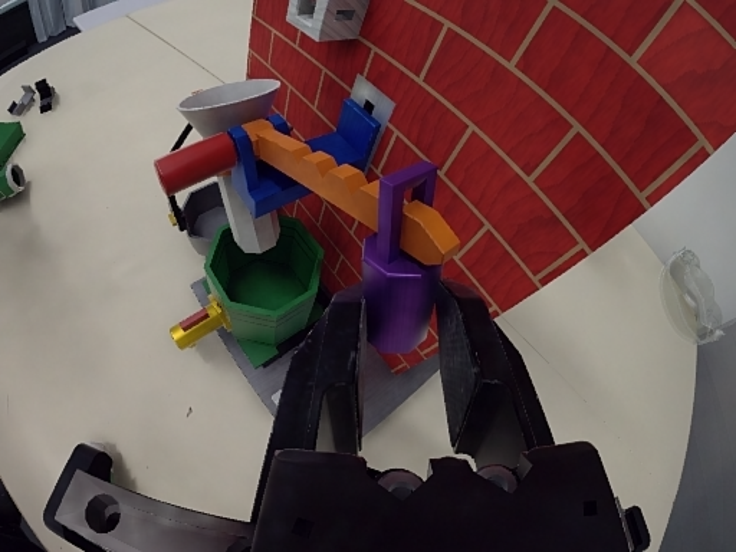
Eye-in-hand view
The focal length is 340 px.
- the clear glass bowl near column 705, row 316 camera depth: 37.8 centimetres
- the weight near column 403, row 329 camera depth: 8.6 centimetres
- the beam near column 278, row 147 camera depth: 9.6 centimetres
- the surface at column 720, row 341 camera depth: 39.9 centimetres
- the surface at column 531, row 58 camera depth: 6.9 centimetres
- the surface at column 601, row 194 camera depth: 7.4 centimetres
